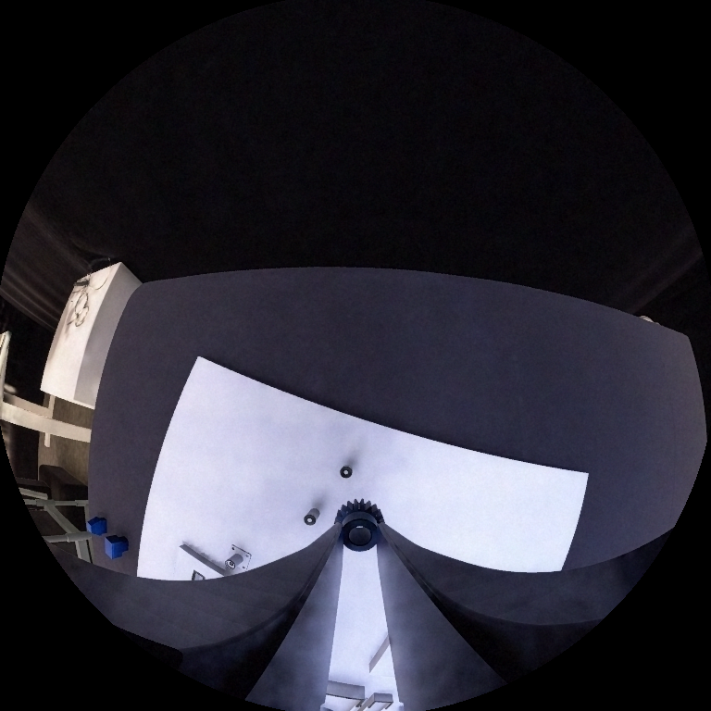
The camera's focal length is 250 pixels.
(1) Estimate the camera's range to the surface at <512, 303>. In m, please. Answer in JSON.
Solution: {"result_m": 0.220}
(2) Let me know the depth of the surface at <450, 540>. In m, please. Answer in JSON.
Solution: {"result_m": 0.138}
(3) The surface at <348, 495> and the surface at <622, 387>: which is further from the camera? Answer in JSON.
Solution: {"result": "surface at <622, 387>"}
(4) Would you say the surface at <210, 433> is behind the surface at <520, 313>, depth-wise, from the camera's view? Answer in JSON.
Solution: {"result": false}
(5) What depth does the camera see the surface at <105, 472> at, in m? Answer in JSON.
Solution: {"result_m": 0.150}
(6) The surface at <450, 540> from the surface at <622, 387>, distance, in m? Answer in JSON.
Solution: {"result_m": 0.285}
